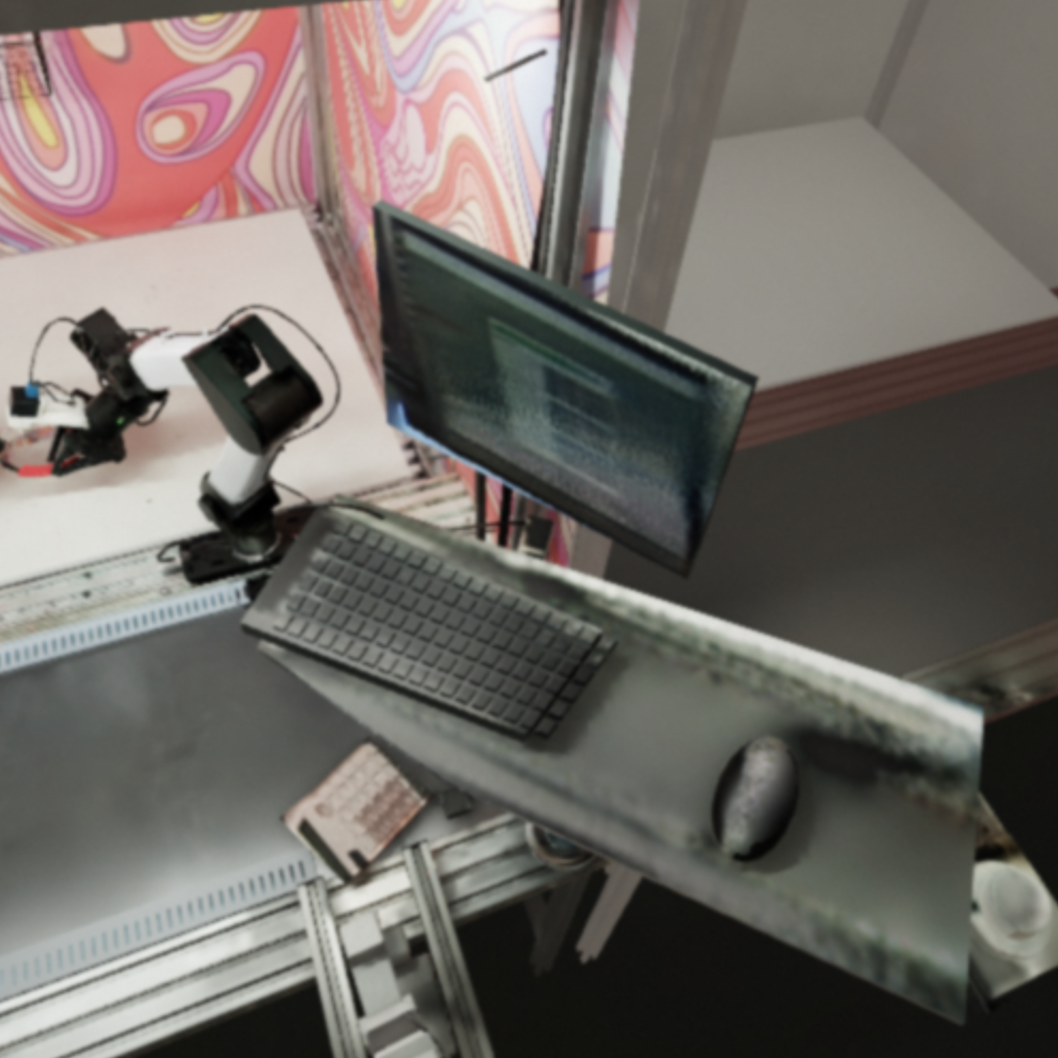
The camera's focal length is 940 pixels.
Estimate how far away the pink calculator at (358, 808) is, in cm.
106.1
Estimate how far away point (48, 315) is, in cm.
158.6
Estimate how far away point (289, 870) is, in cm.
105.4
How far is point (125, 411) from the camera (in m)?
1.215
